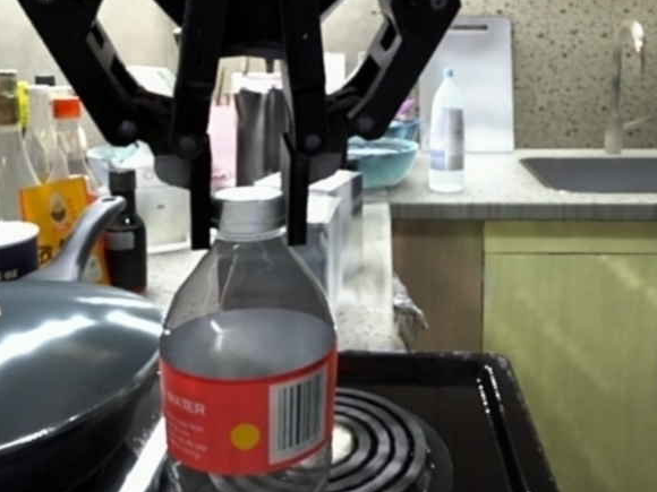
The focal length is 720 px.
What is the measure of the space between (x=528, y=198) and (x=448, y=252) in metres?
0.19

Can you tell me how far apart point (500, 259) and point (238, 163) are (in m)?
0.58

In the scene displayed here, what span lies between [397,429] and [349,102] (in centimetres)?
31.0

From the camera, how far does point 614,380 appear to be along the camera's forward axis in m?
1.49

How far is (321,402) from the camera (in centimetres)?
27.1

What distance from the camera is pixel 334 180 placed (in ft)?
3.09

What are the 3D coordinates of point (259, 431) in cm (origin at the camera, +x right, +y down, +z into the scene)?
(-2.2, 6.1, 25.8)

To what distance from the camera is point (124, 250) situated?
89.8 cm

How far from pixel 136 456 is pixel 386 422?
0.17 metres

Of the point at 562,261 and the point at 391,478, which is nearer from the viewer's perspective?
the point at 391,478

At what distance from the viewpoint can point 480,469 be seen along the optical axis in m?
0.48

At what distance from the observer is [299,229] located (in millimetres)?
262

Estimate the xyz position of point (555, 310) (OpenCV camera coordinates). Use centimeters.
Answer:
(45.4, 12.2, 145.2)

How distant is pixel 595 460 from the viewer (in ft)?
5.05

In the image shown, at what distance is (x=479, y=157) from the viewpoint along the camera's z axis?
1837 mm
